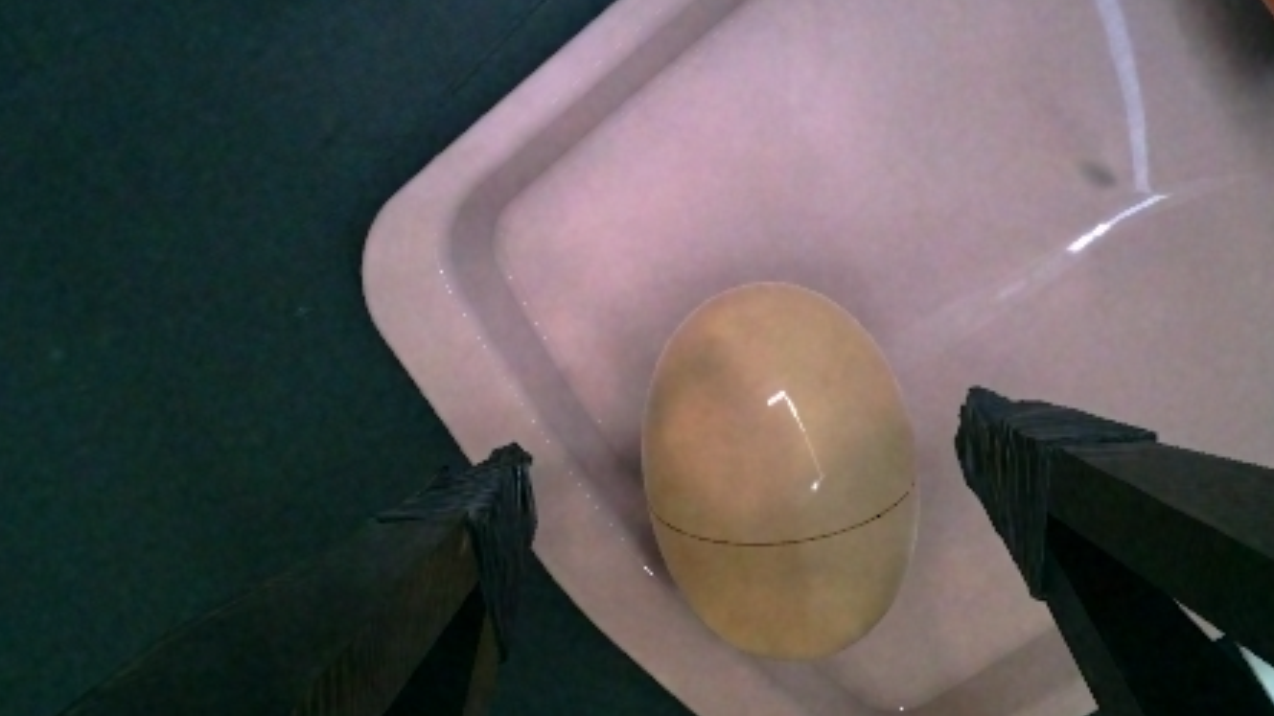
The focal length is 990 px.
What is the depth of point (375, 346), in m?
0.18
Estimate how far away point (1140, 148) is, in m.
0.16
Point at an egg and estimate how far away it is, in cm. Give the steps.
Location: (803, 452)
Edges: (644, 412), (908, 412)
Size in the image = 908 - 644 = 264 px
Real size: about 3.9 cm
Distance from the camera = focal length * real size / size in the image = 990 * 3.9 / 264 = 14.6 cm
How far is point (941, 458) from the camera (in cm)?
17.8
